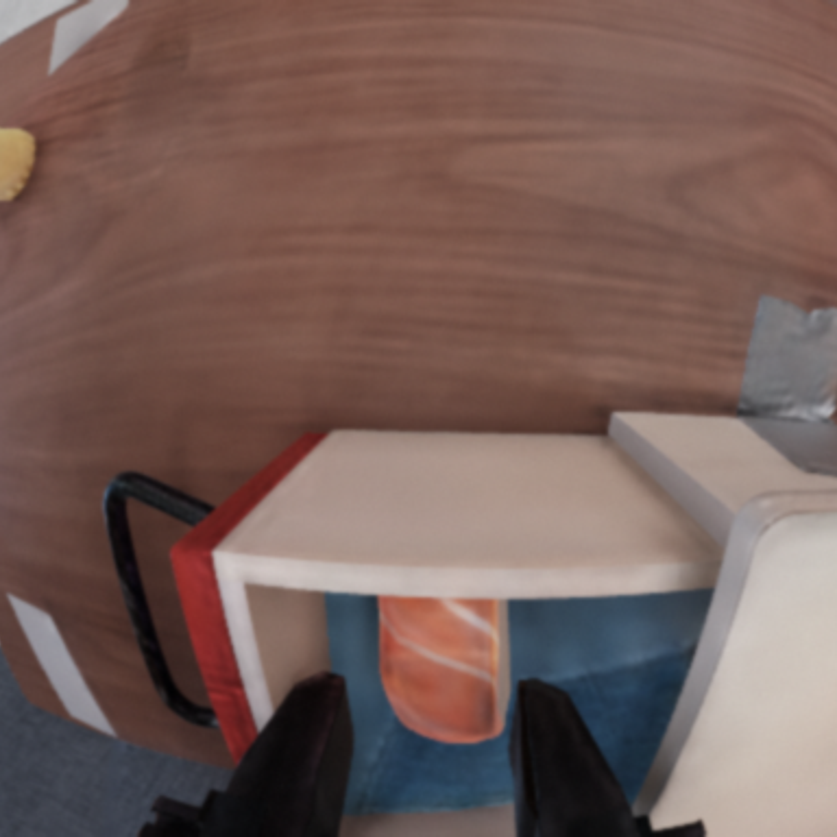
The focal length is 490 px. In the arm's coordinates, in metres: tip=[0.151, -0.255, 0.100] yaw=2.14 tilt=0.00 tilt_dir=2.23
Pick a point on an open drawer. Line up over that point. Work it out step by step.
Open drawer: at (349, 508)
Spot straight below the gripper: (432, 698)
Error right in the picture ≈ -0.015 m
Error up in the picture ≈ 0.049 m
Picture right, in the arm's axes = (cos(yaw), sin(yaw)) = (cos(2.14), sin(2.14)) = (-0.539, 0.842)
Picture up, in the arm's axes = (-sin(yaw), cos(yaw)) = (-0.842, -0.539)
Move = error right · picture right + error up · picture up = -0.015 · (-0.539, 0.842) + 0.049 · (-0.842, -0.539) = (-0.033, -0.039) m
Target = tip + move = (0.151, -0.255) + (-0.033, -0.039) = (0.118, -0.294) m
Distance to move = √((-0.033)² + (-0.039)²) = 0.051 m
Lined up to begin with (within 0.02 m)? 0.051 ≥ 0.02, so no
